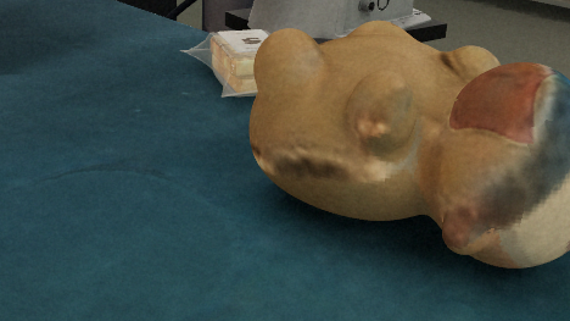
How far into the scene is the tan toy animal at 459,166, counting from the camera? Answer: 428 mm
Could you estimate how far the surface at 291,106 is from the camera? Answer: 472 mm
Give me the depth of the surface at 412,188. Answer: 456 mm
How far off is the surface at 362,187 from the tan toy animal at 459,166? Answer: 58 mm
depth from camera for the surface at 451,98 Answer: 457 mm
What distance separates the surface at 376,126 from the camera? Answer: 430 mm
